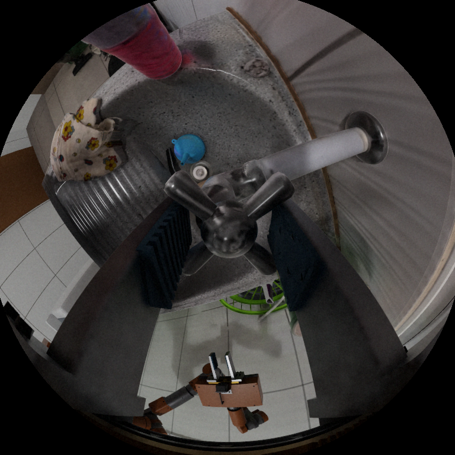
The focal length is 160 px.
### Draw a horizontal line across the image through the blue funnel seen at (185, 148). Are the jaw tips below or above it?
Below

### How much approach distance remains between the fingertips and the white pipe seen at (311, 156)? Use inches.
1.7 inches

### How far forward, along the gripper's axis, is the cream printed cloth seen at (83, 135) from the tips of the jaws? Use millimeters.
161 millimeters

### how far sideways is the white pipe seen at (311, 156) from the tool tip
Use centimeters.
Right by 5.8 centimeters

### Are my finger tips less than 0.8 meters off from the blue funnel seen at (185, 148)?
Yes

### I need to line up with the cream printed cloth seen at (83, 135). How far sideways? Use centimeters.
Left by 25.2 centimeters

